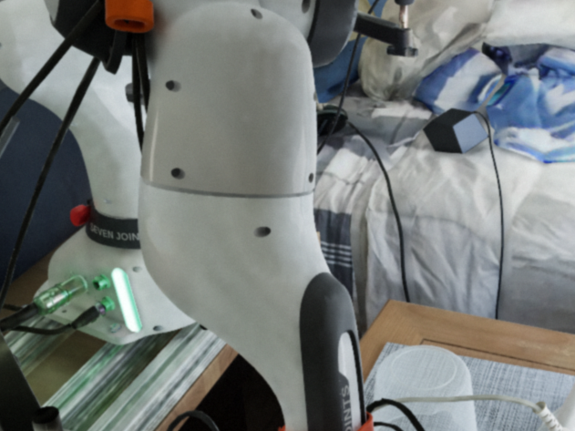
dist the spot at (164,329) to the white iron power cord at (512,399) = 40.2 cm
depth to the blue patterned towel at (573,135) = 167.7 cm
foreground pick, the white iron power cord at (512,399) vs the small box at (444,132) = The white iron power cord
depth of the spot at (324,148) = 171.1 cm
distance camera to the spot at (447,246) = 146.7 cm
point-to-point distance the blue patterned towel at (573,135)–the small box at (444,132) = 26.4 cm
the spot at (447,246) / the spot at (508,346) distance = 32.7 cm
